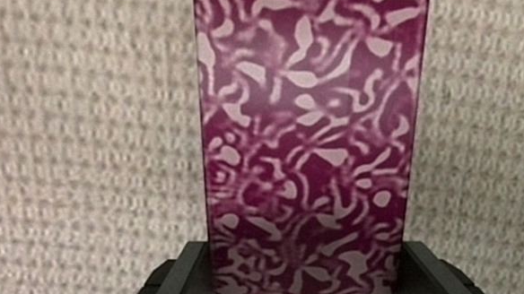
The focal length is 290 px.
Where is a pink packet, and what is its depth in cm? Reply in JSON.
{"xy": [300, 147], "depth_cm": 7.4}
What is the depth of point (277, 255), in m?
0.081
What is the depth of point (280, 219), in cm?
7.9
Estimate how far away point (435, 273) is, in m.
0.069
